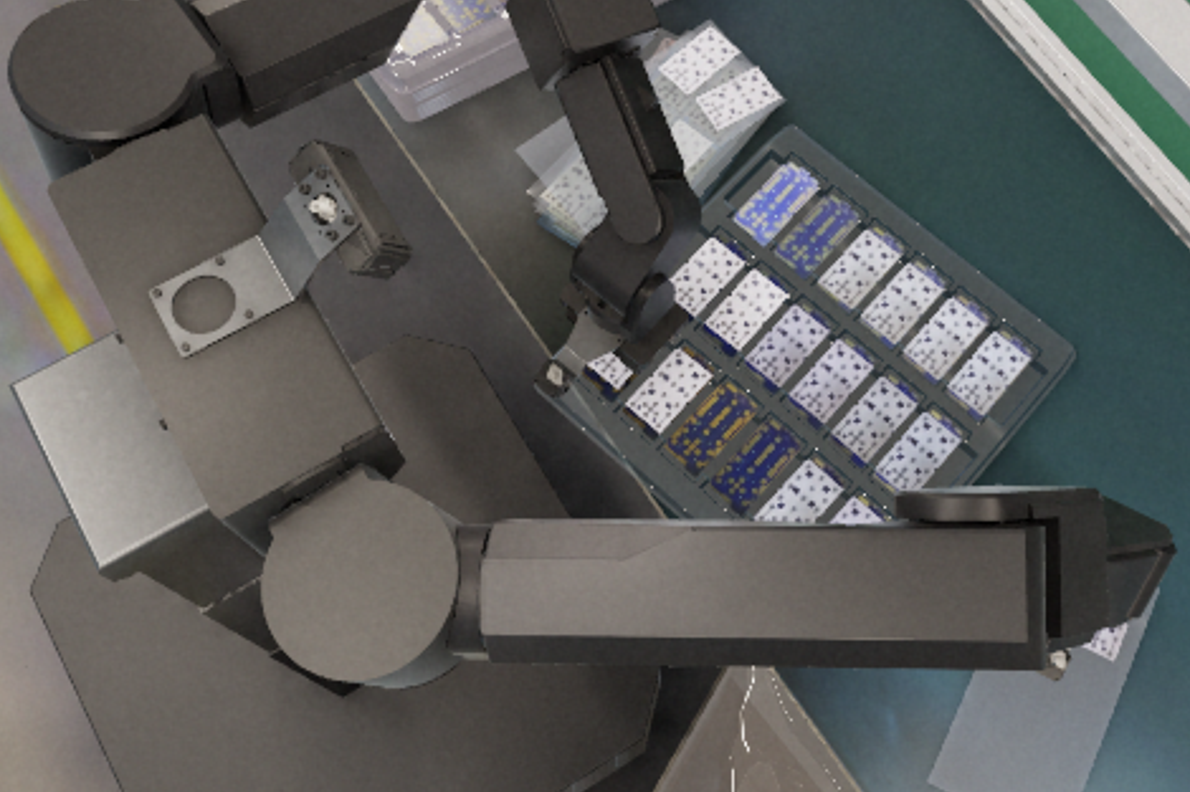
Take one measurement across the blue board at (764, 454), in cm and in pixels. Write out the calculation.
Actual size ≈ 9.0 cm
Opposite edges: (724, 499), (787, 430)
Size in the image = √((787 − 724)² + (499 − 430)²) = 93 px
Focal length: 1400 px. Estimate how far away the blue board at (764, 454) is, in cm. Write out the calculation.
Distance from the camera = focal length × actual size ÷ size in the image = 1400 × 9.0 ÷ 93 = 135.5 cm
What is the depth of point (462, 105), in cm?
146.2
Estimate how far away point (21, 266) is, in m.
2.126
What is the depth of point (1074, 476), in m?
1.346
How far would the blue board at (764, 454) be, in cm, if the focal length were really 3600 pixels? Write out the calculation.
Distance from the camera = focal length × actual size ÷ size in the image = 3600 × 9.0 ÷ 93 = 348.4 cm
